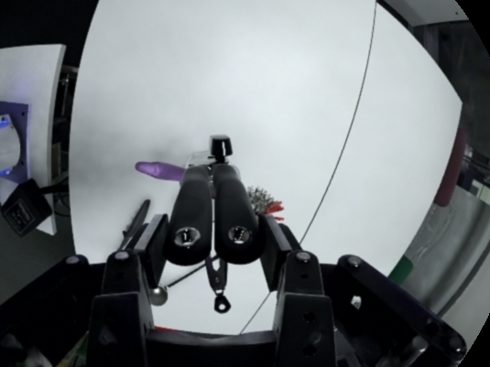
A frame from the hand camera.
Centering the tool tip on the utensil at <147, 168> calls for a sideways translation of 7.8 cm to the left.
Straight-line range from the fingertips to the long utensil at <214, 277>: 22.0 cm.
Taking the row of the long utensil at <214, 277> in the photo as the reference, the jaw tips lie above it.
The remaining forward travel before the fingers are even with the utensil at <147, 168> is 12.9 cm.
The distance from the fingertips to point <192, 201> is 2.6 cm.
